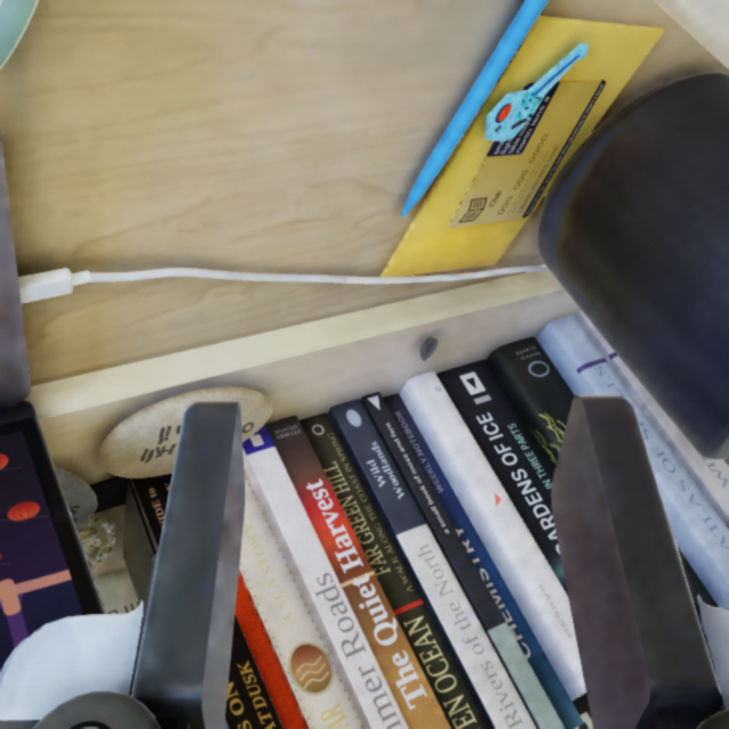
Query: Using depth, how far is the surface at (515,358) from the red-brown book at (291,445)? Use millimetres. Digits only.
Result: 159
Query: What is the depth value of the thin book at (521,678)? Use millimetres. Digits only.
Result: 411
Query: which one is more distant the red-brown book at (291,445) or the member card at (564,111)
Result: red-brown book
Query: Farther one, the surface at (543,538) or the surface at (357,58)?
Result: surface at (543,538)
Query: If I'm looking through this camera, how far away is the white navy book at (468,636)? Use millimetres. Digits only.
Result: 418
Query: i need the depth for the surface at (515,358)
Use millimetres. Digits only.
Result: 518
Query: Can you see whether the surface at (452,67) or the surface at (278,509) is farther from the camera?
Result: surface at (278,509)
